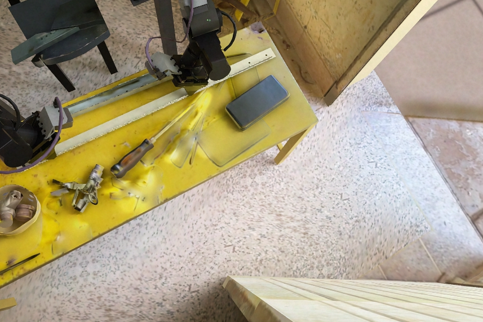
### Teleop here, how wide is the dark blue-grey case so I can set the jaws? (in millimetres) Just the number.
87

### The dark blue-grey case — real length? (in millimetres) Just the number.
179

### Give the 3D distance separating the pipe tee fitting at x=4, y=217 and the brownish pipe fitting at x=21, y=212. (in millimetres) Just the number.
40

